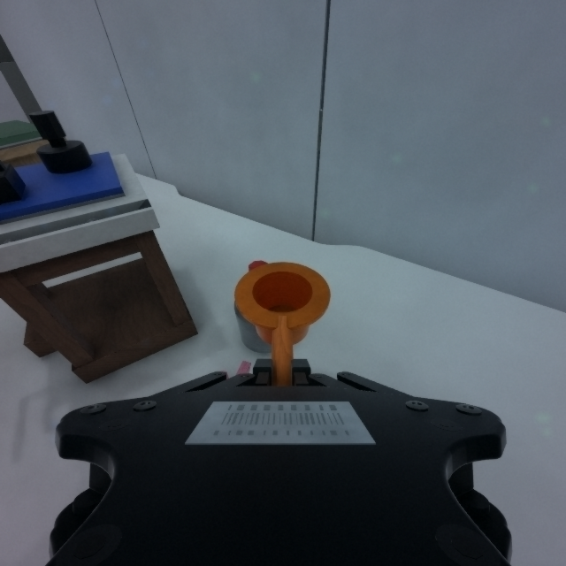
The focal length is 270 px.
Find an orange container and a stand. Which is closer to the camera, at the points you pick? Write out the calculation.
Orange container: at (280, 298), depth: about 17.5 cm
Stand: at (130, 309), depth: about 26.7 cm
Depths: 17.5 < 26.7
Answer: orange container
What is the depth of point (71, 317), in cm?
26.1
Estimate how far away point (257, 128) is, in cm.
36.8
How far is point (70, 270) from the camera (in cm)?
17.7
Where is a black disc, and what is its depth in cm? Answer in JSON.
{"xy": [61, 149], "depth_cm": 19.8}
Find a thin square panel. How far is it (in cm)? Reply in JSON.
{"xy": [38, 202], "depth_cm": 16.9}
